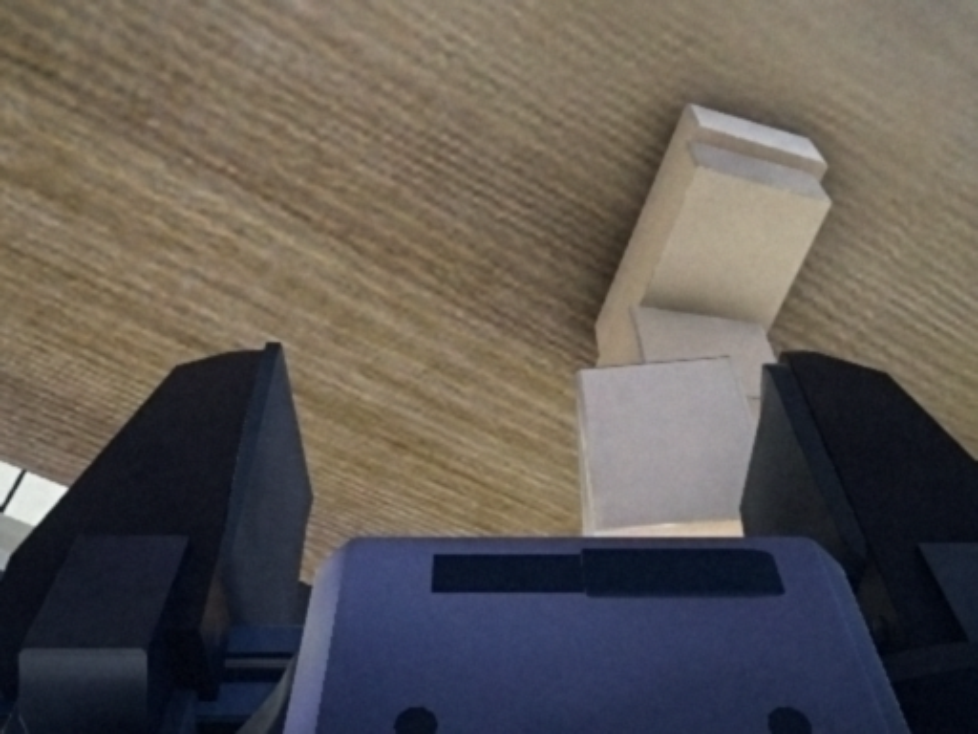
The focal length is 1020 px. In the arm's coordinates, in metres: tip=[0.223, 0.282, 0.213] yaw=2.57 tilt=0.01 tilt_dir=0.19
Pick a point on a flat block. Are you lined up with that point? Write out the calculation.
Flat block: at (730, 222)
Spot straight below the gripper: (514, 102)
Gap right in the image ≈ 0.044 m
Gap up in the image ≈ -0.015 m
Image right, in the arm's axes = (cos(yaw), sin(yaw)) = (cos(2.57), sin(2.57)) = (-0.841, 0.541)
Image up, in the arm's axes = (-sin(yaw), cos(yaw)) = (-0.541, -0.841)
Move = gap right × image right + gap up × image up = 0.044 × (-0.841, 0.541) + (-0.015) × (-0.541, -0.841) = (-0.029, 0.036) m
Target = tip + move = (0.223, 0.282) + (-0.029, 0.036) = (0.194, 0.318) m
Length of the move = √((-0.029)² + 0.036²) = 0.046 m
Lined up (within 0.02 m)? 0.046 ≥ 0.02, so no
